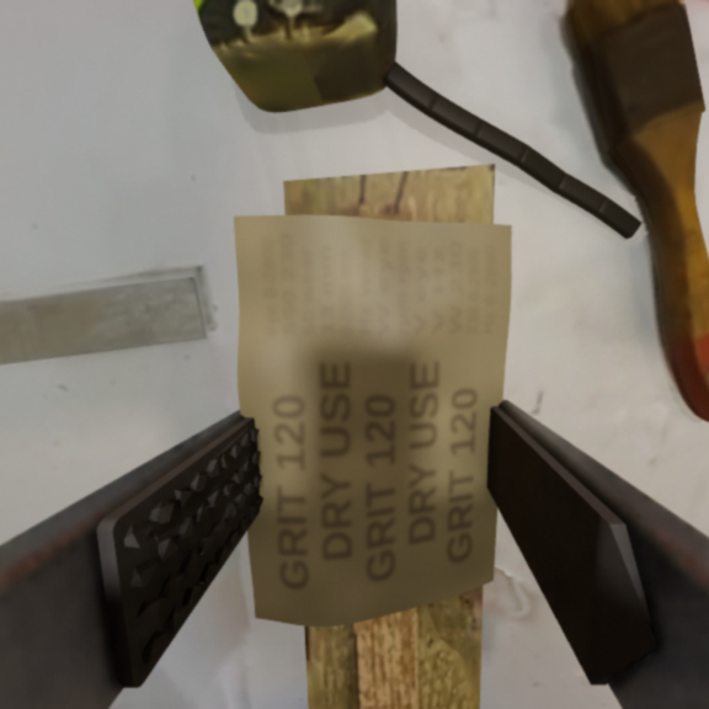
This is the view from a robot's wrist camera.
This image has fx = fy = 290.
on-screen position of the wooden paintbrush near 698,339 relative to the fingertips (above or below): Above.
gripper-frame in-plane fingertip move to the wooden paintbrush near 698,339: Right 128 millimetres / up 27 millimetres.
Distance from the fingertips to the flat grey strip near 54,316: 158 millimetres.
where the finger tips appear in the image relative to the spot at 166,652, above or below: Above.
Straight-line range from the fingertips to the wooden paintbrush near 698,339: 136 millimetres.
